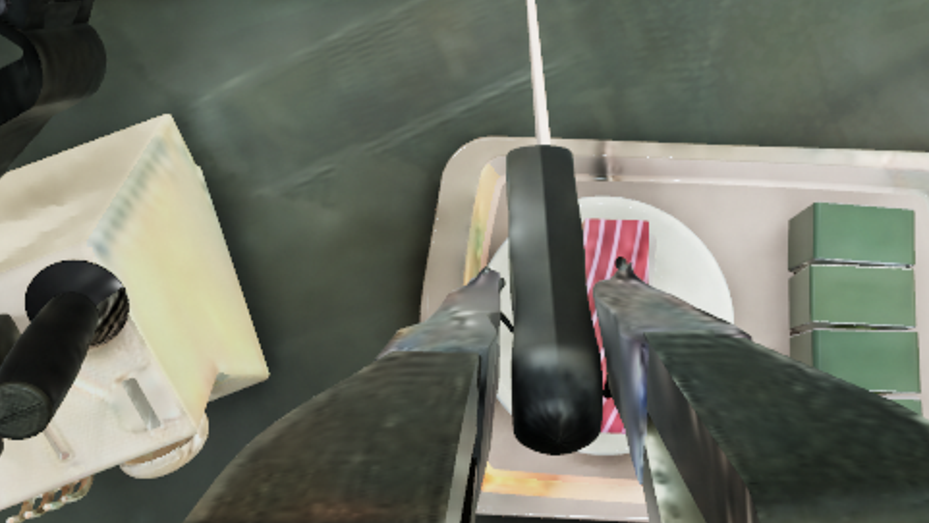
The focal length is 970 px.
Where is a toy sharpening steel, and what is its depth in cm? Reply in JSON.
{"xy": [87, 307], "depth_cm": 24.9}
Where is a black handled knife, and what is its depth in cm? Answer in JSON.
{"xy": [547, 363], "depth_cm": 12.9}
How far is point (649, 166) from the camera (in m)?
0.388
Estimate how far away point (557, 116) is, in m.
0.402
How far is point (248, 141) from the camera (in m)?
0.403
